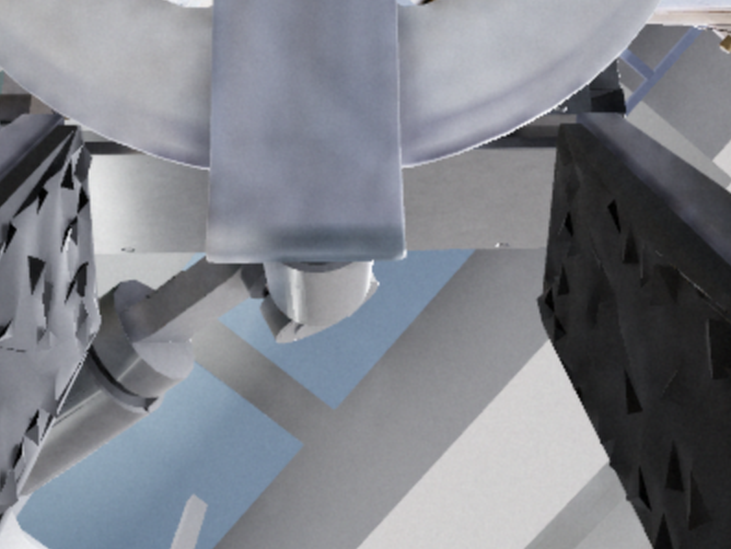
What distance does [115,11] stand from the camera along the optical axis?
0.413 feet

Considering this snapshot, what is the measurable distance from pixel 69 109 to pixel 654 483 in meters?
0.10

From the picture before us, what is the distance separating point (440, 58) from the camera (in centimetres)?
12.8

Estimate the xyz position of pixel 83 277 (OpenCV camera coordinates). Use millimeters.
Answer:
(-27, 0, 87)

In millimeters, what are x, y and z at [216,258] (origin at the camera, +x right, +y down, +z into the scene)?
(-19, -2, 116)

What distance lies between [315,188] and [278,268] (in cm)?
22.7

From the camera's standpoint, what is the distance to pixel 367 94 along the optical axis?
0.12m

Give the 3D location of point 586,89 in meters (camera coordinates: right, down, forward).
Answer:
(0.055, -0.046, 0.228)

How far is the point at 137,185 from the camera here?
0.833ft

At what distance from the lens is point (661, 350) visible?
0.06 m

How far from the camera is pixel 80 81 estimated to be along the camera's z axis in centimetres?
13.1

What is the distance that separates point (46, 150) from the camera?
7.9cm

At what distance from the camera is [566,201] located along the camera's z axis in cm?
8.8

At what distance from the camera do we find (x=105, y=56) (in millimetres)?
128

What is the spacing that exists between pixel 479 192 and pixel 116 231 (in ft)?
0.38
